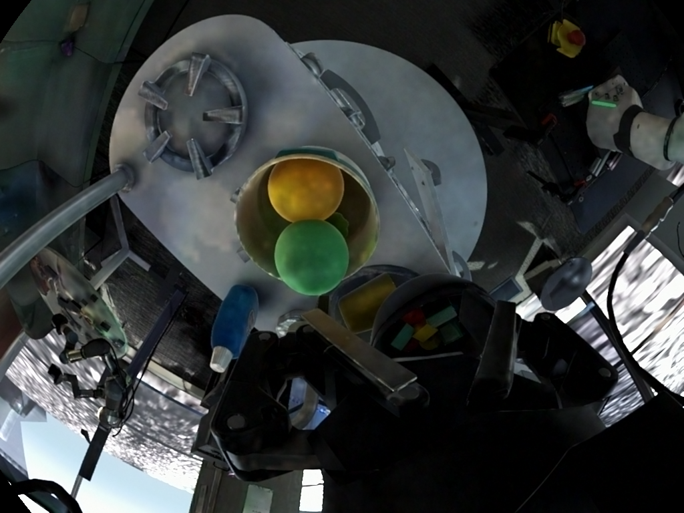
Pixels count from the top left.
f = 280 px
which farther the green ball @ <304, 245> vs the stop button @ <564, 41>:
The stop button.
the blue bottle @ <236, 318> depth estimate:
32.3 cm.
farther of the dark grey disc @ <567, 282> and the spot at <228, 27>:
The dark grey disc @ <567, 282>.
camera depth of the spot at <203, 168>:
25.8 cm.
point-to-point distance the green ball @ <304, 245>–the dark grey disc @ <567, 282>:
188.0 cm.
